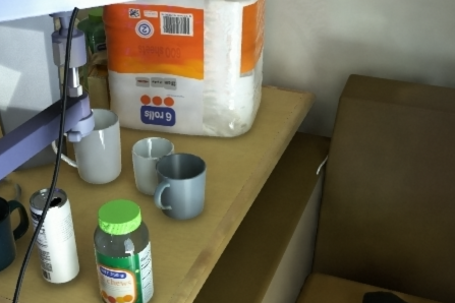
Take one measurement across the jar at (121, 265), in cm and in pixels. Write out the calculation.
Actual span: about 7.9 cm
Edge pixels: (96, 268), (151, 263)
Span in the image = sqrt((151 - 96)^2 + (268 - 263)^2) = 55 px
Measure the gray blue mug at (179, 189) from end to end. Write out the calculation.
Actual span: about 11.9 cm
Edge pixels: (177, 219), (182, 153)
Span in the image = sqrt((182 - 177)^2 + (219 - 153)^2) = 66 px
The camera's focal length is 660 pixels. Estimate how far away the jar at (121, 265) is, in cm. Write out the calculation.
Distance = focal length * actual span / span in the image = 660 * 7.9 / 55 = 94.8 cm
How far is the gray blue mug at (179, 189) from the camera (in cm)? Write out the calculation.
Distance = focal length * actual span / span in the image = 660 * 11.9 / 66 = 119.0 cm
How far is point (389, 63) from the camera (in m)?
1.490
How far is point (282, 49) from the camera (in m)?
1.574
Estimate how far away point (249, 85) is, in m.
1.362
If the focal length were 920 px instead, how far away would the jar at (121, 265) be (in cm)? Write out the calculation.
Distance = focal length * actual span / span in the image = 920 * 7.9 / 55 = 132.1 cm
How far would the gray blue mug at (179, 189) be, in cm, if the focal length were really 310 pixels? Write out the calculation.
Distance = focal length * actual span / span in the image = 310 * 11.9 / 66 = 55.9 cm
